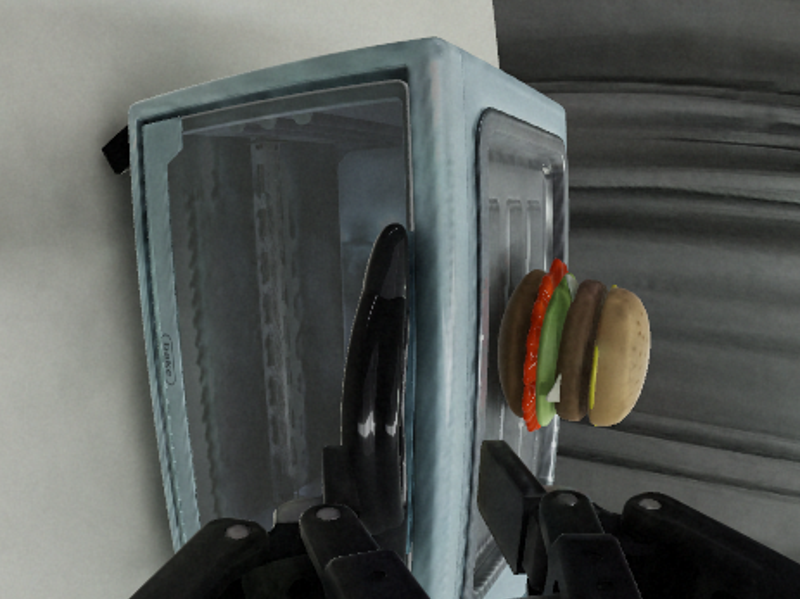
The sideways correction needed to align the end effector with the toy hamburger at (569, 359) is 8 centimeters right.
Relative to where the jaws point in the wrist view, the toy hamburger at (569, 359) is 1 centimeter up.
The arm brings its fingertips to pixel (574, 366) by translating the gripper 9 centimeters right, 1 centimeter up and 8 centimeters forward.
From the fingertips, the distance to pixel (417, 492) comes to 8 centimeters.
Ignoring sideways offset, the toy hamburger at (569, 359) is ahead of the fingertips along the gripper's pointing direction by 8 centimeters.
